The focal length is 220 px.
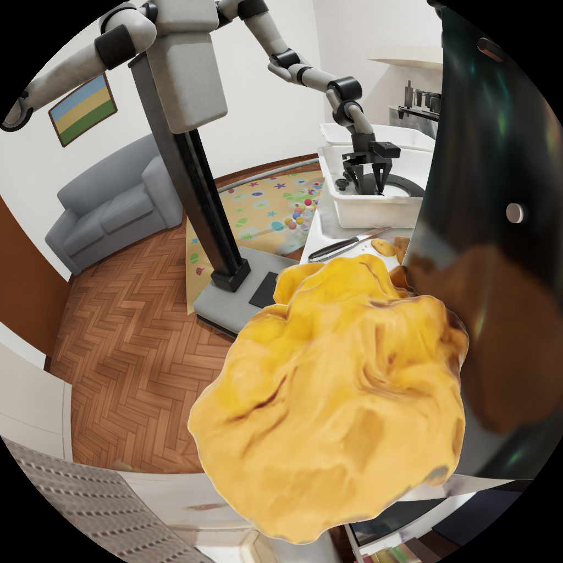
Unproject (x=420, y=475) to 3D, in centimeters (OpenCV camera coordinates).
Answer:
(8.0, 11.1, 7.3)

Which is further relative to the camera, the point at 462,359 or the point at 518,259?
the point at 462,359

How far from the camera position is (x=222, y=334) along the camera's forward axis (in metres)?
1.121

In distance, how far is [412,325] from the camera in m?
0.150

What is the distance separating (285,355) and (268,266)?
949 millimetres

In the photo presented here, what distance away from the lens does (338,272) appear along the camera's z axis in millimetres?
214

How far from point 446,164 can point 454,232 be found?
69 millimetres

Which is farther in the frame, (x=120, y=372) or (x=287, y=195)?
(x=287, y=195)

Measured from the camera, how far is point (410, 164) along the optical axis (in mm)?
521

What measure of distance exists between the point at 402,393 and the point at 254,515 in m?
0.141

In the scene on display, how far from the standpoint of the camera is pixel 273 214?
1.726 metres

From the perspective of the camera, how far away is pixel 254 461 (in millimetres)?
117

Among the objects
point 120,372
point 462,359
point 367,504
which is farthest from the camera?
point 120,372

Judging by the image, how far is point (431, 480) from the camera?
0.242 ft

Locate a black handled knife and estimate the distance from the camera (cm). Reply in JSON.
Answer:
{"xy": [340, 248], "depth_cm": 37.2}

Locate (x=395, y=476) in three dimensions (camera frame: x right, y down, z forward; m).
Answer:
(0.063, 0.108, 0.077)

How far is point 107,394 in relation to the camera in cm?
92.1

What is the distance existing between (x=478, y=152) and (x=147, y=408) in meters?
1.391
